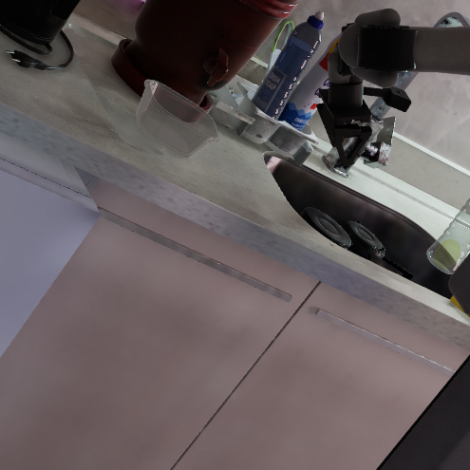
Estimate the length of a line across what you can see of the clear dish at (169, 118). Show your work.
Physical size ≈ 13.3 cm
Edges: (140, 101), (210, 144)
Apparent size = √((210 - 140)² + (144 - 101)²) = 82 px
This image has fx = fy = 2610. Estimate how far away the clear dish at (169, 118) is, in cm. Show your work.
Distance = focal length × physical size / apparent size = 2610 × 13.3 / 82 = 423.3 cm
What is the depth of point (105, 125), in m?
4.077
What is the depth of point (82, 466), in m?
4.325
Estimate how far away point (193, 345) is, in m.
4.270
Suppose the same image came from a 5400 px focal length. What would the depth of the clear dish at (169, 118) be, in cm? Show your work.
Distance = focal length × physical size / apparent size = 5400 × 13.3 / 82 = 875.9 cm
